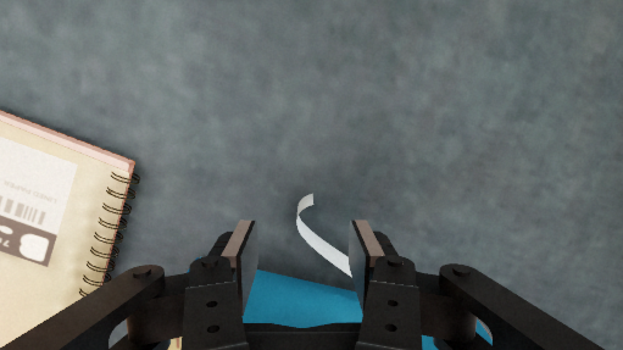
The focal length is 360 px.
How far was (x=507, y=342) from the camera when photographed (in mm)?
84

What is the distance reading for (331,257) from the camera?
0.597ft

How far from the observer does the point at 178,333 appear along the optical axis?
106 mm

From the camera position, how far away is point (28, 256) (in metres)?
0.187

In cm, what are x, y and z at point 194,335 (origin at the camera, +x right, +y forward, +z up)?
(-2.3, 7.1, -3.2)

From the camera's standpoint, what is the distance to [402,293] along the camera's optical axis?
8.6 centimetres

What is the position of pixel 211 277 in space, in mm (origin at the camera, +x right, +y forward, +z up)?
(-28, 103, -29)

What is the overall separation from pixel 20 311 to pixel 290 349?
197 mm

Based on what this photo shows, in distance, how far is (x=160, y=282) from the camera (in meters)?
0.103

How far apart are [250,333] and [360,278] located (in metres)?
0.057

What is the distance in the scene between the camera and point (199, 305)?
0.266 feet

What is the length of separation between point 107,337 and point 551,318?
105 mm

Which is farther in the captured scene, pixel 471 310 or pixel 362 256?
pixel 362 256

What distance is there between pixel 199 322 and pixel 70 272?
0.156 m

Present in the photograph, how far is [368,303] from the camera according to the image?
0.082 metres

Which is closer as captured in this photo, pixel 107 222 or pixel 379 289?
pixel 379 289

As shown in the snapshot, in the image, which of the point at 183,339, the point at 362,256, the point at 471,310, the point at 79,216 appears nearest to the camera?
the point at 183,339
